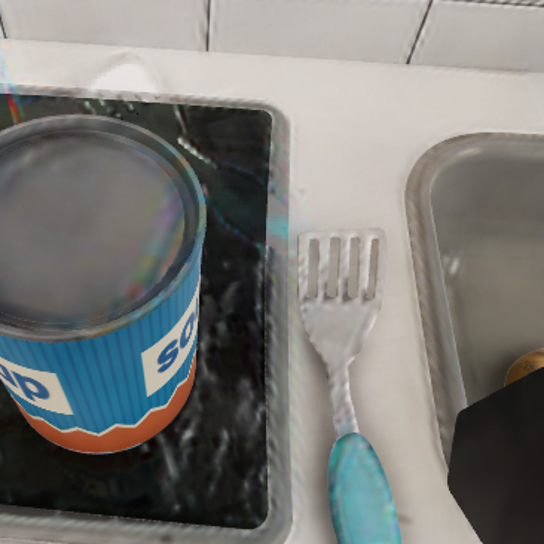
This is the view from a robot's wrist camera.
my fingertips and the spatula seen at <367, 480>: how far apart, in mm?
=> Around 123 millimeters.
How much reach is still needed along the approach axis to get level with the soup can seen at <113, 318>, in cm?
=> Around 5.0 centimeters.
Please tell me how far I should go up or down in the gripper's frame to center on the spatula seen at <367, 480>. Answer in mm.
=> 68 millimeters down.
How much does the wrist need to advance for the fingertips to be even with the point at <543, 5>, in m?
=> Around 0.225 meters.
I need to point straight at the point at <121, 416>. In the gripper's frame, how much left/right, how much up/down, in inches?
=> 0.7 inches to the left, 1.6 inches down.
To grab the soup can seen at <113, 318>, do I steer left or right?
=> Left.
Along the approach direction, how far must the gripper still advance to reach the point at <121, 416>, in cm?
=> Around 7.9 centimeters.
